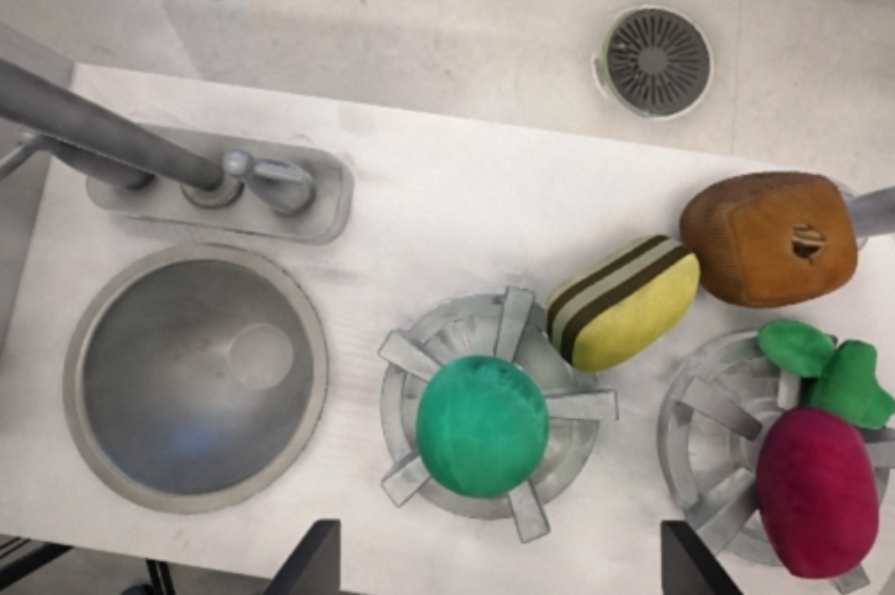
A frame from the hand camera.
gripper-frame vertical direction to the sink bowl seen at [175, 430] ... down
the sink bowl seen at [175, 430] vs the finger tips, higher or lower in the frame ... higher
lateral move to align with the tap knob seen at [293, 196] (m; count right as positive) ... -0.115
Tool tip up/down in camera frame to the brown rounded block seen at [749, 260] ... up
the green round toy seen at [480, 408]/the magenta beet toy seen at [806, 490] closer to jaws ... green round toy
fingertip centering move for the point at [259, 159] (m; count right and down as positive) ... -0.121, -0.133
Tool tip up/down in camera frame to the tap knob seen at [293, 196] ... up
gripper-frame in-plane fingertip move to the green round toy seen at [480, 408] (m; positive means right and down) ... -0.008, -0.019
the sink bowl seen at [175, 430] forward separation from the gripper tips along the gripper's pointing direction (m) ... 0.144
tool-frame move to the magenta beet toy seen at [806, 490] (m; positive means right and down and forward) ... 0.135, 0.020, 0.050
